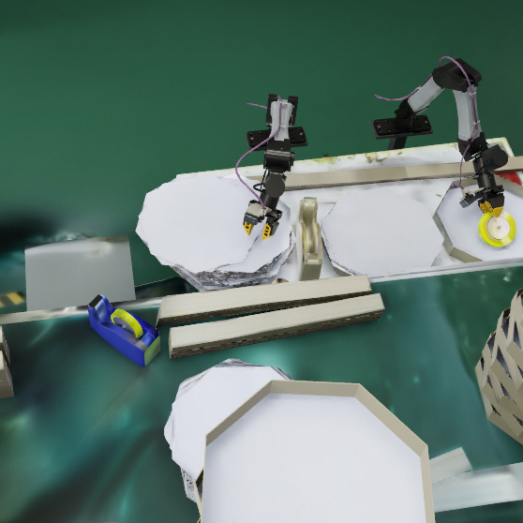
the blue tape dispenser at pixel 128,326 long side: 23 cm
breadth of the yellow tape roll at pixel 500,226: 13 cm
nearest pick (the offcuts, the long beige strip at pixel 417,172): The offcuts
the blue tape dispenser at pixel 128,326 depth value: 231 cm
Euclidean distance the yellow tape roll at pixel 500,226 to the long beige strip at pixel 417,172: 34 cm
